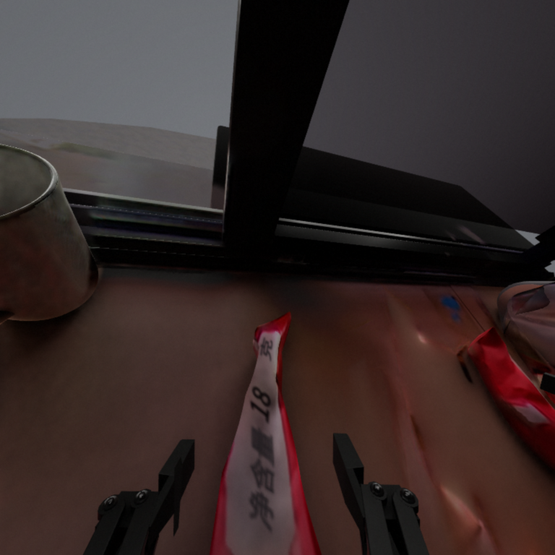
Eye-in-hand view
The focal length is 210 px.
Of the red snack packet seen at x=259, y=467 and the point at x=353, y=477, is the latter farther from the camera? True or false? False
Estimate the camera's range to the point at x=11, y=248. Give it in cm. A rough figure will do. 11 cm
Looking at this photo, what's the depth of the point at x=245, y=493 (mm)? 109 mm
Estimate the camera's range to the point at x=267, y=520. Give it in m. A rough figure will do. 0.10 m
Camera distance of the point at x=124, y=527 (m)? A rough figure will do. 0.07 m
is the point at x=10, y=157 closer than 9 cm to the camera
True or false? False
